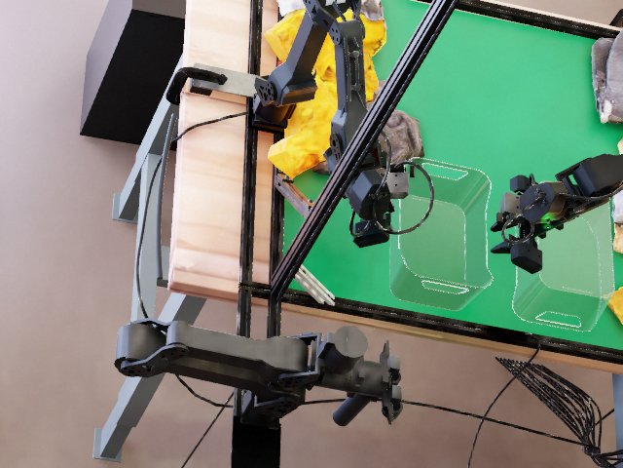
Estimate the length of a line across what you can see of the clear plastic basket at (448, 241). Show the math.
True size: about 27.0 cm
Edge pixels: (440, 161), (440, 309)
Size in pixels = 309 - 161 = 148 px
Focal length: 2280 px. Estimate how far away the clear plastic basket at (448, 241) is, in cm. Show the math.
Depth = focal length * true size / size in pixels = 2280 * 27.0 / 148 = 415.9 cm
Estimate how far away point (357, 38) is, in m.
3.805
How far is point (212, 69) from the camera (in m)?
4.169
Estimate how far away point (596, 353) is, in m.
4.115
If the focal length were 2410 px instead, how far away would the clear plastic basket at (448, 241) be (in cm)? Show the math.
Depth = focal length * true size / size in pixels = 2410 * 27.0 / 148 = 439.7 cm
